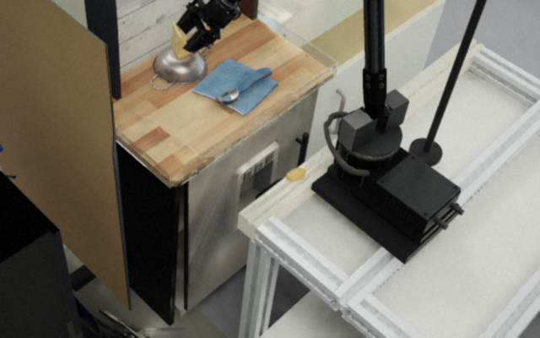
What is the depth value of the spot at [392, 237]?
1.12 m.
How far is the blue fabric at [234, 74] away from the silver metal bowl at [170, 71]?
0.11 m.
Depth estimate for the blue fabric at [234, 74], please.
1.31 m.
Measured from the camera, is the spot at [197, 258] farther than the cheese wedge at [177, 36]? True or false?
True.
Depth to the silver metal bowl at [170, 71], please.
1.28 m.
